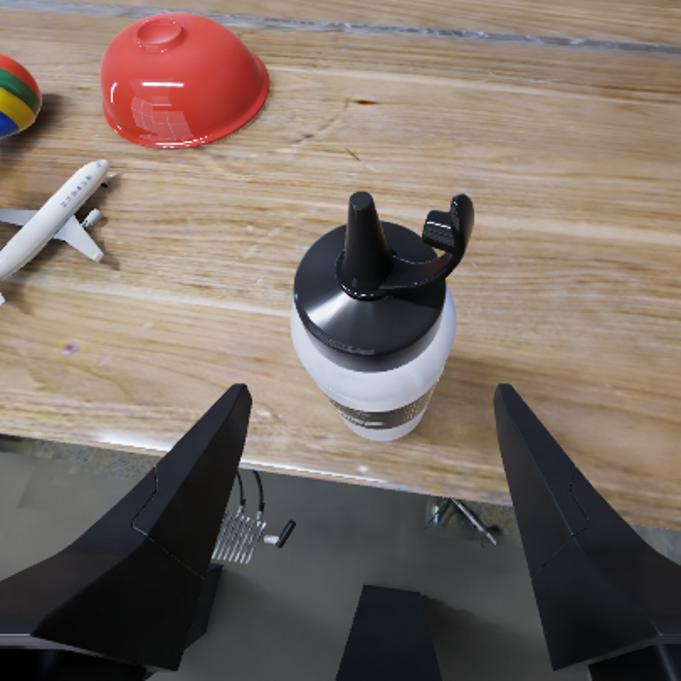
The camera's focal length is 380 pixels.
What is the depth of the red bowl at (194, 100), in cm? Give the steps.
Physical size ~ 13.1 cm
Edges: (177, 11), (192, 147)
Apparent size = sqrt((192 - 177)**2 + (147 - 11)**2) = 137 px
Distance = focal length * physical size / apparent size = 380 * 13.1 / 137 = 36.3 cm
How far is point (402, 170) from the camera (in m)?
0.349
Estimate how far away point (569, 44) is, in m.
0.427
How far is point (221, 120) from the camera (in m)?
0.356
